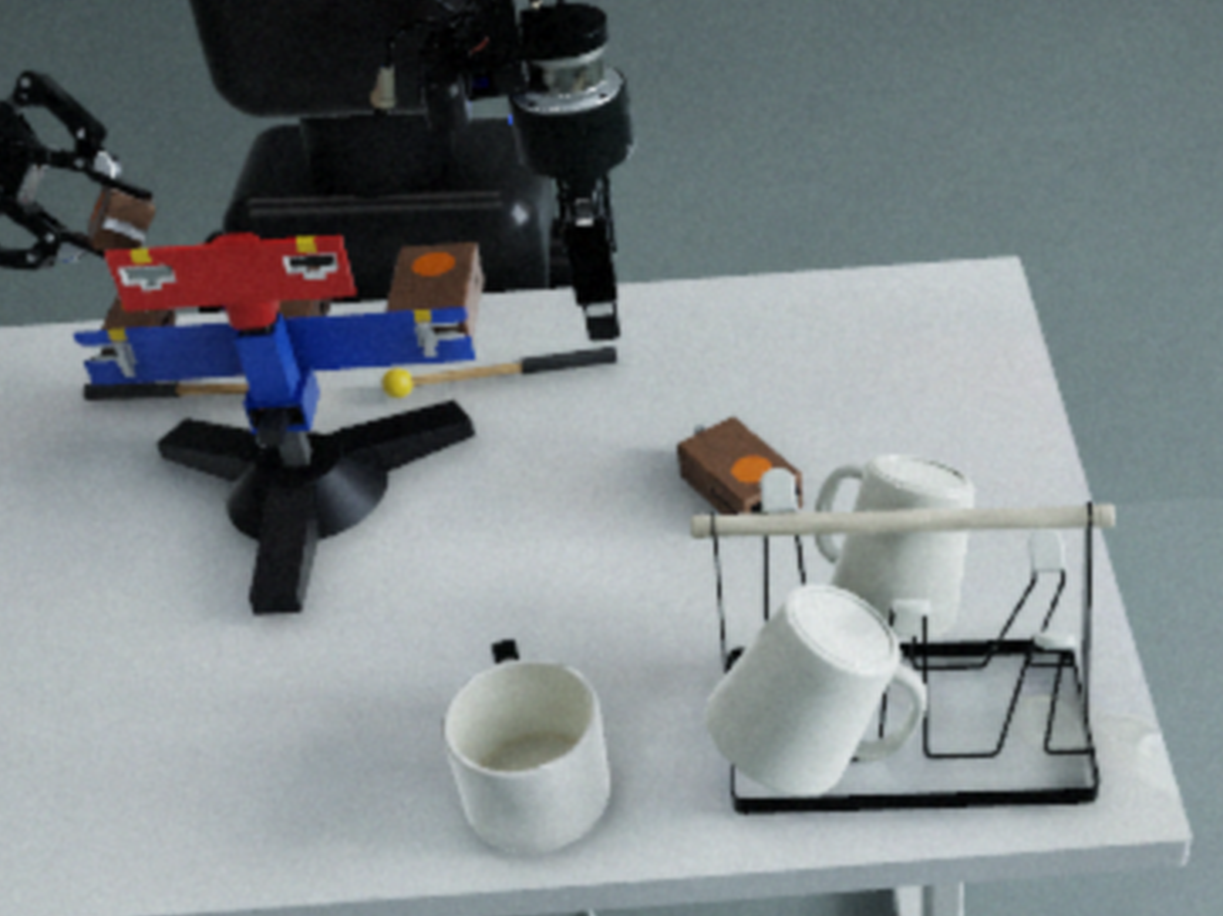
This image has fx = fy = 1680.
The real width of the white cup @ [554, 739] is roughly 9 centimeters.
The camera sees the long bar @ [385, 341] at a depth of 116 centimeters.
The estimated length of the white cup @ [554, 739] is 13 centimeters.
Measured from the camera, the farther of the mallet @ [560, 362] and the white cup @ [554, 739] is the mallet.
In camera coordinates, the short bar @ [244, 284] has a depth of 108 centimeters.
